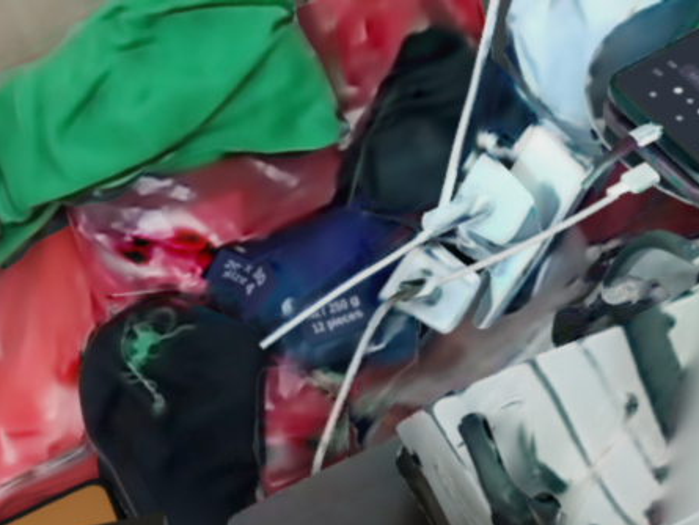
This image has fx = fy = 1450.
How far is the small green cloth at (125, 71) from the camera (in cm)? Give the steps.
Actual size ≈ 8.3 cm
Endpoints: (101, 6), (161, 168)
Apparent size = √((161 - 101)² + (168 - 6)²) = 173 px
Distance from the camera = focal length × actual size / apparent size = 1450 × 8.3 / 173 = 69.6 cm
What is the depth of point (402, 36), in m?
0.743
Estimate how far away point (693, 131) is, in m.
0.662
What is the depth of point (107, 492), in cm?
70.3
